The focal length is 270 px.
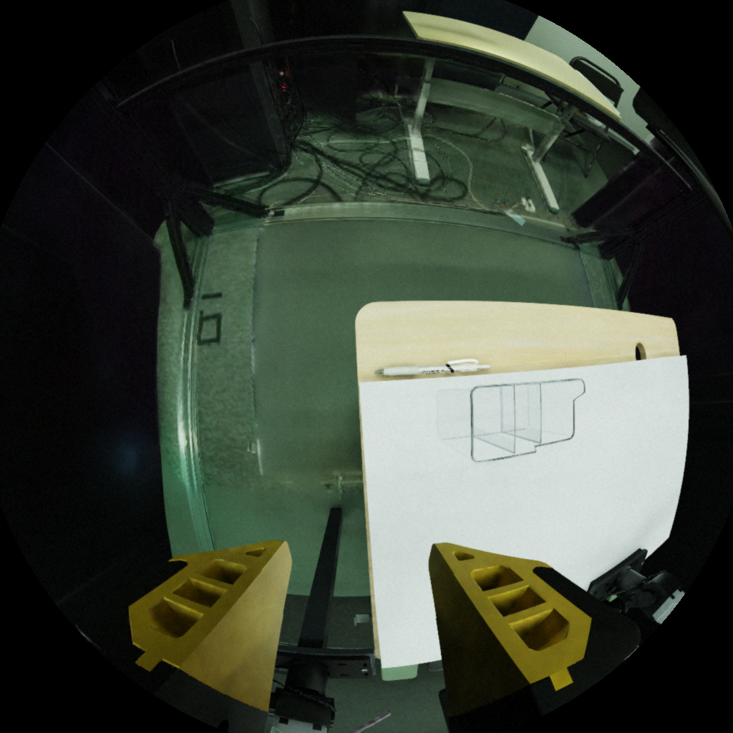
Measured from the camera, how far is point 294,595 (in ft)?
2.77

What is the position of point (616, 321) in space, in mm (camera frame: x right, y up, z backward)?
(454, 82, -335)

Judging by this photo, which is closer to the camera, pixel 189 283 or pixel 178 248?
pixel 178 248

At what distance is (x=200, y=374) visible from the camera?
0.93 m

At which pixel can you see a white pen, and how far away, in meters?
[398, 371], 0.305 meters

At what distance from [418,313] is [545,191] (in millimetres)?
1449

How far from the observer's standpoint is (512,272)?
100.2cm

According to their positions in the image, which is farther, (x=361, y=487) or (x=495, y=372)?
(x=361, y=487)

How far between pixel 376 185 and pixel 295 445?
3.739 feet

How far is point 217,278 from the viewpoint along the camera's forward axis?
976 mm

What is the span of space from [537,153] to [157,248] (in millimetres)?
2105

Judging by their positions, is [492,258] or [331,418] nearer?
[331,418]

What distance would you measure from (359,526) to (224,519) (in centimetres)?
55.8

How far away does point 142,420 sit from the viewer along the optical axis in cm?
79.9

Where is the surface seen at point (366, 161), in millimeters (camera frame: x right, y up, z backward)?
(-2, 998, -1050)

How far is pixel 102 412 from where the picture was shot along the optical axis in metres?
0.58

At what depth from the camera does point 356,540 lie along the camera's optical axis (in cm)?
88.3

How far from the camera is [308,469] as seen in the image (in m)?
0.91
